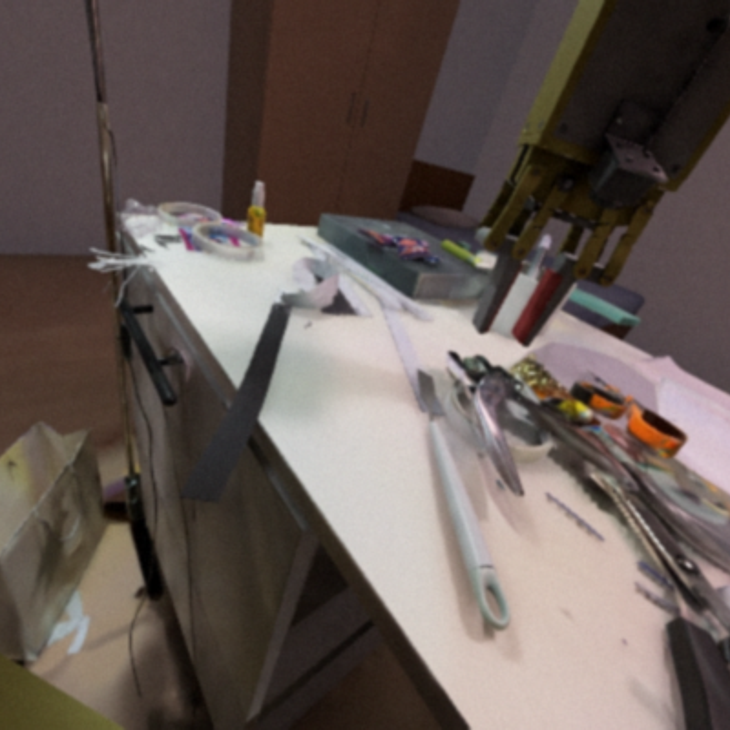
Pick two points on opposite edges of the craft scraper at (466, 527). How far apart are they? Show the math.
Actual span ≈ 17.4 cm
Edges: (417, 379), (501, 631)
Span in pixels = √((501 - 417)² + (631 - 379)²) = 266 px
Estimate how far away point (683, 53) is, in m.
0.184
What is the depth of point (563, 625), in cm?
17.6
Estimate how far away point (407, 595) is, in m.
0.169
